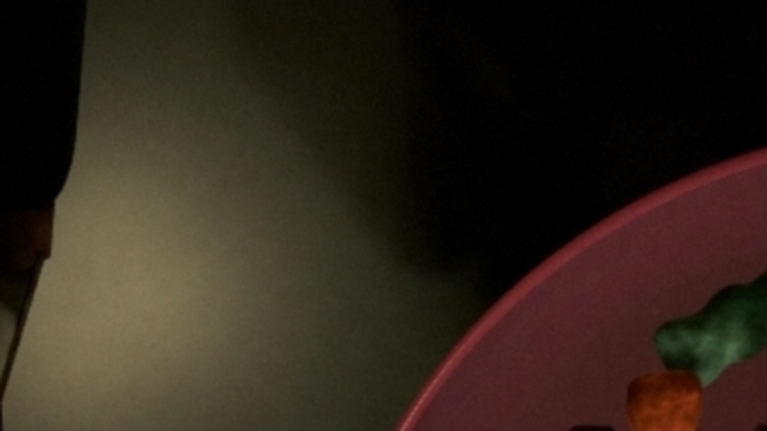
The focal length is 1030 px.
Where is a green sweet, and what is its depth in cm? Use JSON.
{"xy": [734, 335], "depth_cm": 16.7}
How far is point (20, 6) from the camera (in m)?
0.07
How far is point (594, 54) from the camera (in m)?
0.17
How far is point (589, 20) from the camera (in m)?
0.17
